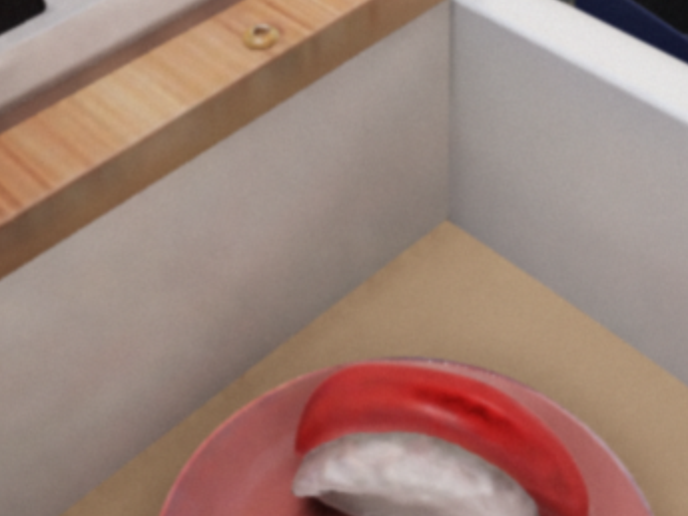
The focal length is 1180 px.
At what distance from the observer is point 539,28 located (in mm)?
244

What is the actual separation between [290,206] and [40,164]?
63 mm

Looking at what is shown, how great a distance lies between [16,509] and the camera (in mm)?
244

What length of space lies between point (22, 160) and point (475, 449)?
0.328 ft

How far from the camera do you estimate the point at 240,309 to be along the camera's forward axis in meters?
0.26

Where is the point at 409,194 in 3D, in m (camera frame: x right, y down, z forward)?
(0.015, -0.015, 0.285)

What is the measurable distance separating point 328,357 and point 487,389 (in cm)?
6.0

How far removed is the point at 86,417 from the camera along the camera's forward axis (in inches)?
9.60

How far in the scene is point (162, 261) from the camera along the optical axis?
234 millimetres

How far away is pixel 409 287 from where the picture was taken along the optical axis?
0.29 metres

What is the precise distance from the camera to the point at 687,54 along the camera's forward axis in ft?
1.18

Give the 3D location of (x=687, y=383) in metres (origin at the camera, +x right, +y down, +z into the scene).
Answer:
(0.074, 0.027, 0.266)

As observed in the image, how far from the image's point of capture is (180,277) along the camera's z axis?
9.49 inches

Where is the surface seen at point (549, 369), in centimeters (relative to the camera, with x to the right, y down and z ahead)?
(4.6, 2.5, 27.0)

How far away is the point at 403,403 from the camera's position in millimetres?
230
